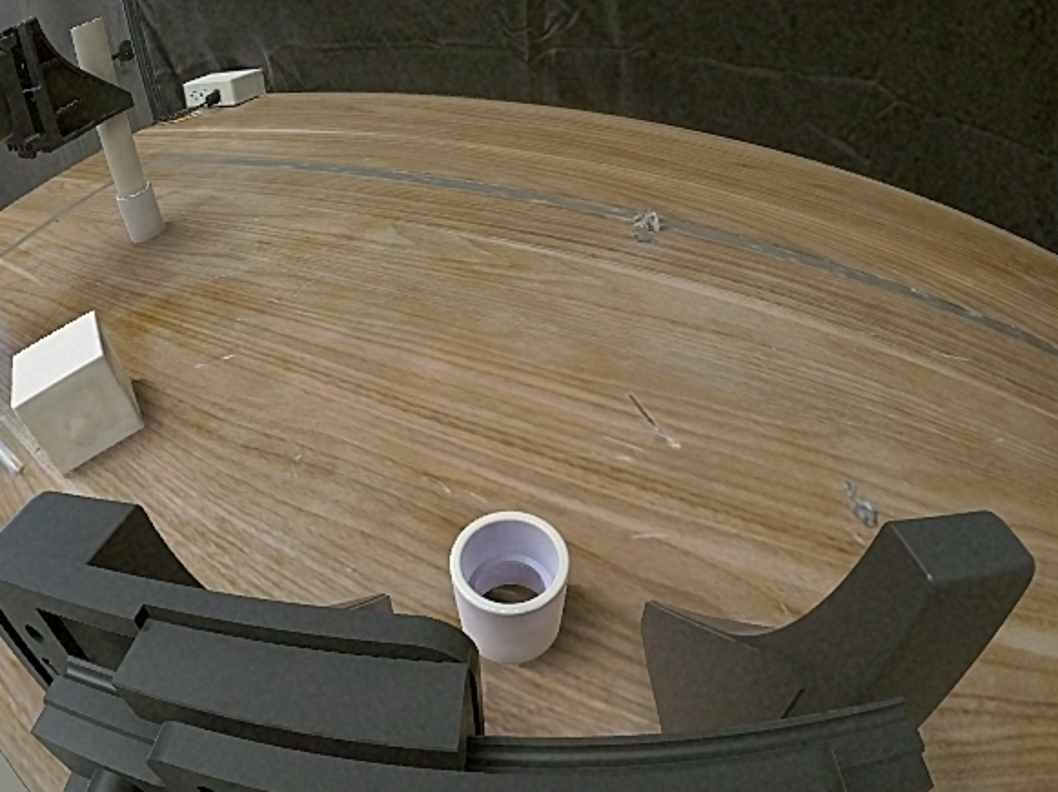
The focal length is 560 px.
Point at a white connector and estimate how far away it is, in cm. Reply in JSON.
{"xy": [501, 556], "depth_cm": 17.6}
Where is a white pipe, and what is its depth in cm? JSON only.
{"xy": [141, 224], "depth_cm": 39.1}
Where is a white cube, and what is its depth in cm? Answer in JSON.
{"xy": [97, 392], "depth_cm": 21.9}
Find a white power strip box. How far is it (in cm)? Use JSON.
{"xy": [233, 95], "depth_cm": 71.6}
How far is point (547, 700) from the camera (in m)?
0.161
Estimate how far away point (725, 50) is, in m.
0.499
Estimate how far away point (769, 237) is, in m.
0.379
